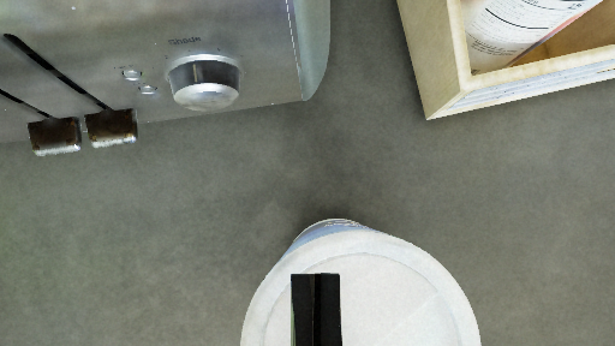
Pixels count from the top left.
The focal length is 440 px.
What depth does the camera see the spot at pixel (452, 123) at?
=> Approx. 32.4 cm.
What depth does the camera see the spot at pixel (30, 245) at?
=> Approx. 32.5 cm.
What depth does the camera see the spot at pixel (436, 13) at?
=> Approx. 24.9 cm.
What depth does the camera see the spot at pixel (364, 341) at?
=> Approx. 14.0 cm.
